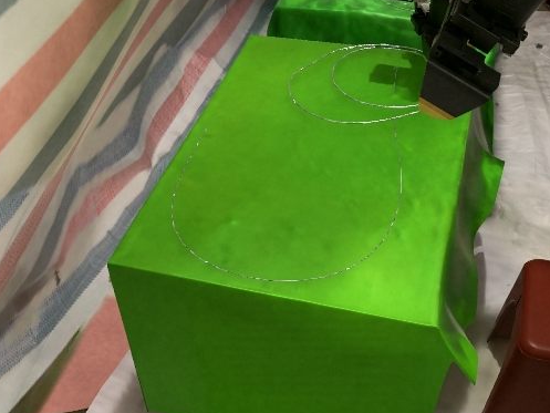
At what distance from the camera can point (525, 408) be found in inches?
46.64

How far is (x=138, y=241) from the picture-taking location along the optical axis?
973 mm

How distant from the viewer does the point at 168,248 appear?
0.960m

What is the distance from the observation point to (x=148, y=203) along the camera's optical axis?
3.384 ft

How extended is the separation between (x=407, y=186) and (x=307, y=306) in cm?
26.5

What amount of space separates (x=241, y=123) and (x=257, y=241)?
11.15 inches

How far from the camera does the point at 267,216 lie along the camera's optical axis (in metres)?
0.999

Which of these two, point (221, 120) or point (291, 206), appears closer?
point (291, 206)

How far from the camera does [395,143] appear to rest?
111.4cm

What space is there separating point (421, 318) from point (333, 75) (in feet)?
1.855

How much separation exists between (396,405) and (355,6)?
2.726ft

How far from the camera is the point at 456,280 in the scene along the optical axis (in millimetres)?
941

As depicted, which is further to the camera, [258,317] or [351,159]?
[351,159]

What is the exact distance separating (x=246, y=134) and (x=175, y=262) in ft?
0.973

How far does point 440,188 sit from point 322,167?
179mm

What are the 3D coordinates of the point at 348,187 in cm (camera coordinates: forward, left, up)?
(103.8, -10.7, 2.8)

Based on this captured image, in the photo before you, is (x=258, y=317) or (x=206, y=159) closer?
(x=258, y=317)

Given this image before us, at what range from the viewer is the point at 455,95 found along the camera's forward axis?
0.589 metres

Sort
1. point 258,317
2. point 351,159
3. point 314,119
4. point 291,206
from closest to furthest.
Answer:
point 258,317 → point 291,206 → point 351,159 → point 314,119

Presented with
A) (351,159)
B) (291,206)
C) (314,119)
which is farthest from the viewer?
(314,119)

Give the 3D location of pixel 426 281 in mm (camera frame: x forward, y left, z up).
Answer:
(894, -192, -95)

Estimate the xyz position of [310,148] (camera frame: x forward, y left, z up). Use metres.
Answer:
(1.112, -0.056, 0.091)

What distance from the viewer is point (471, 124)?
1.199m
